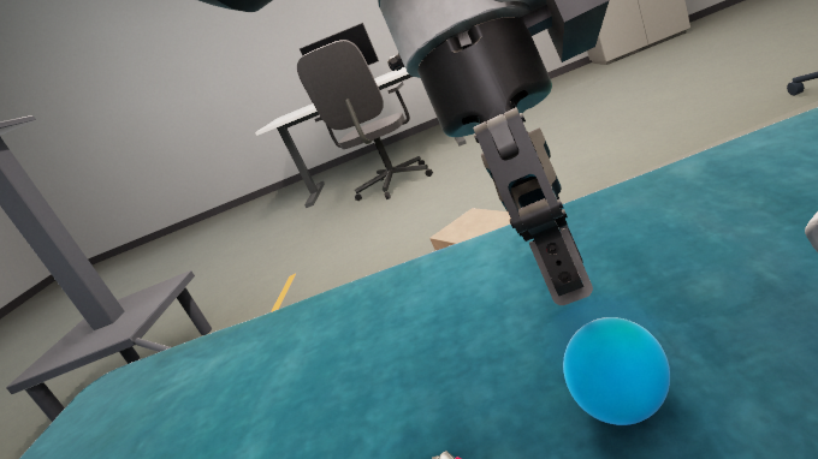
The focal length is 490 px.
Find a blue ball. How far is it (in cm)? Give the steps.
Location: (597, 370)
Opposite edges: (581, 407), (653, 335)
Span in pixels = √((653 − 581)² + (407 − 335)²) = 102 px
Physical span ≈ 6.1 cm
Depth = focal length × physical span ÷ span in pixels = 490 × 6.1 ÷ 102 = 29.3 cm
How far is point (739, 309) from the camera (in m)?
0.356
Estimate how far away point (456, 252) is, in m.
0.614
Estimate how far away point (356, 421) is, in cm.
39.9
